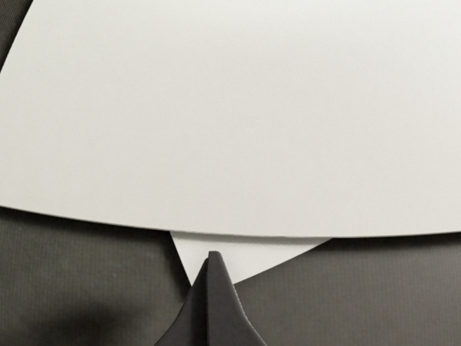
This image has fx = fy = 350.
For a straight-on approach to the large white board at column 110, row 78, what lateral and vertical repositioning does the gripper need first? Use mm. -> 46 mm left, 35 mm up
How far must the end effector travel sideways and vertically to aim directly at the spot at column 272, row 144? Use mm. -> 21 mm right, 17 mm up
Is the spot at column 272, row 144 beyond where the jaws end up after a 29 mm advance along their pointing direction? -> yep
